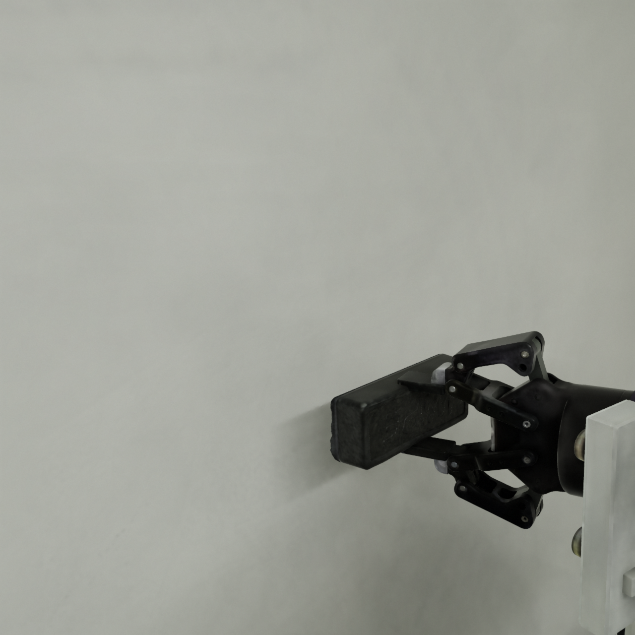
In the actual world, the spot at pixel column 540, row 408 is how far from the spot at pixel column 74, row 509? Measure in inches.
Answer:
12.4
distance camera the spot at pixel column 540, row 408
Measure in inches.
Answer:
21.6
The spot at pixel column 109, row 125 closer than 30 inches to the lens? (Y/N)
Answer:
Y.
